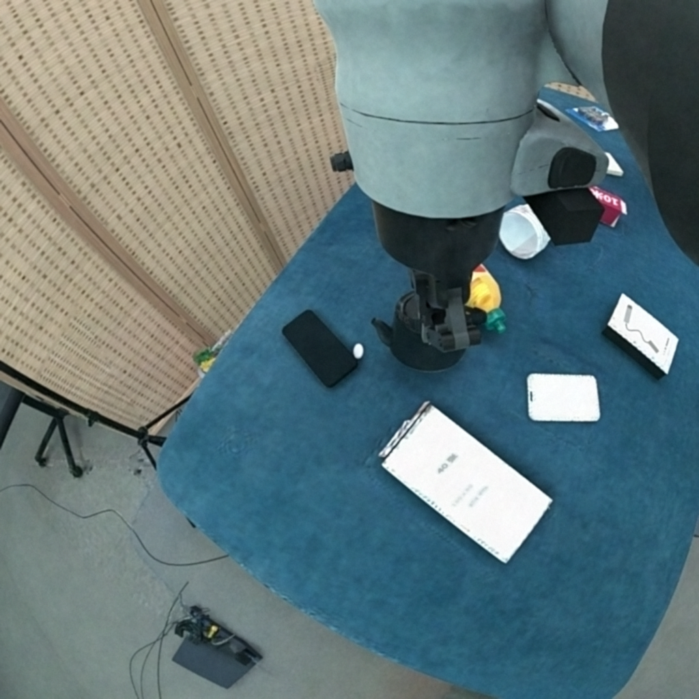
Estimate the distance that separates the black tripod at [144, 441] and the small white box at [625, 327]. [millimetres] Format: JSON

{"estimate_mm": 1114}

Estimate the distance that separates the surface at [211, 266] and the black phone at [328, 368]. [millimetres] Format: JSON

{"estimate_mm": 907}

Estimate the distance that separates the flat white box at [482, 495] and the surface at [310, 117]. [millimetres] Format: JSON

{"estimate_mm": 1232}

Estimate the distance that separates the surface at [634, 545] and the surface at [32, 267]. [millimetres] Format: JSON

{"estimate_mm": 1247}

